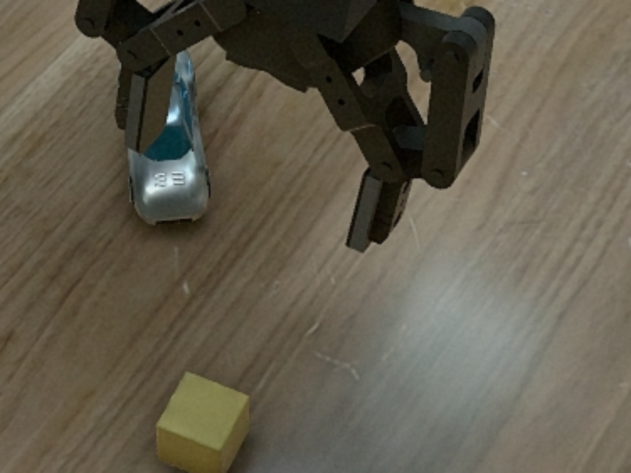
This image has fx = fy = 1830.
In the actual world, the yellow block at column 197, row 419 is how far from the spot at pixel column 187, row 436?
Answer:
0.8 cm
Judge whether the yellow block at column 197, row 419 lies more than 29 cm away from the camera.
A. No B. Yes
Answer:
B
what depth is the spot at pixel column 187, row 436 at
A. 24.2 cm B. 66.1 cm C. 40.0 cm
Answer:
B
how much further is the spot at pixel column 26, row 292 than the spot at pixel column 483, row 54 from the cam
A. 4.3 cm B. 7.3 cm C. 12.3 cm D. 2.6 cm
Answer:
C
